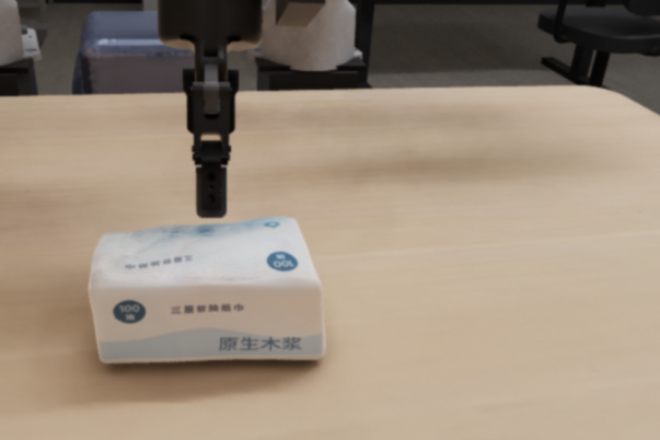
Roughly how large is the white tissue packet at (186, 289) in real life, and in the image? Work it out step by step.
Actual span ≈ 14.7 cm
Endpoints: (88, 291), (321, 287)
Span in the image = √((321 − 88)² + (291 − 287)²) = 233 px
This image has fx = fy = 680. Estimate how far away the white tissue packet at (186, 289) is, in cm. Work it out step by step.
Depth = focal length × actual span / span in the image = 680 × 14.7 / 233 = 42.9 cm
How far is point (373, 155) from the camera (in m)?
0.794
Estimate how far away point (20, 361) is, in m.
0.464
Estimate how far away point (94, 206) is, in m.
0.653
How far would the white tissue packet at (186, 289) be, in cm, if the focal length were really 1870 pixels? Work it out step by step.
Depth = focal length × actual span / span in the image = 1870 × 14.7 / 233 = 118.0 cm
